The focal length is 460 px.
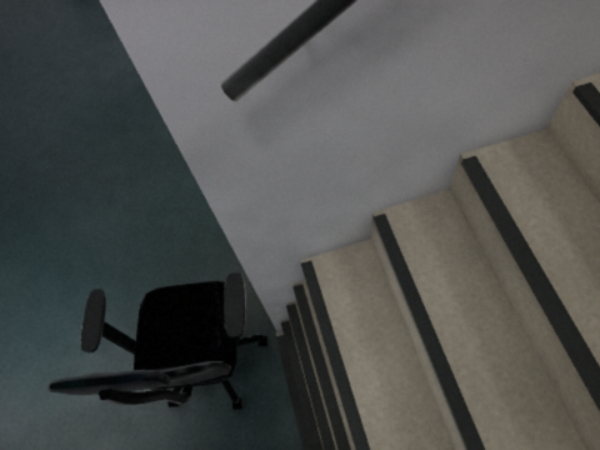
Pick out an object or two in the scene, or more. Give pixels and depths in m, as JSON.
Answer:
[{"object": "office chair", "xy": [168, 351], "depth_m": 1.907}]

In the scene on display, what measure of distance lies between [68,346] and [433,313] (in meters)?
2.040

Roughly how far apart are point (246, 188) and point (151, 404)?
63.13 inches

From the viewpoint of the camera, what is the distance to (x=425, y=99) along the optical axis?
41.26 inches

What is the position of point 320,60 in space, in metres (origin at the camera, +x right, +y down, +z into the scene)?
(0.038, -0.308, 0.868)

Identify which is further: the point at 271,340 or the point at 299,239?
the point at 271,340

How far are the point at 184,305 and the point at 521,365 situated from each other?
4.400 ft

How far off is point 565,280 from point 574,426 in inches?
13.58

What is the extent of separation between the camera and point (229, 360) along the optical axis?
1867 millimetres

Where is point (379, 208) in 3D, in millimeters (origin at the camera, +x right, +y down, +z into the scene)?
(242, -52, 1418)

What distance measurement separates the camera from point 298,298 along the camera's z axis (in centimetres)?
169.6

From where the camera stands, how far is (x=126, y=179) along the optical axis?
2.959m

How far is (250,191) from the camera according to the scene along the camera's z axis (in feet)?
3.799

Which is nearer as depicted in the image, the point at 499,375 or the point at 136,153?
the point at 499,375

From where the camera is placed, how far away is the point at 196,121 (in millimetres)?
909

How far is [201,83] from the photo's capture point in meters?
0.834

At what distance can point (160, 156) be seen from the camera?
118.85 inches

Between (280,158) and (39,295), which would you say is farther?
(39,295)
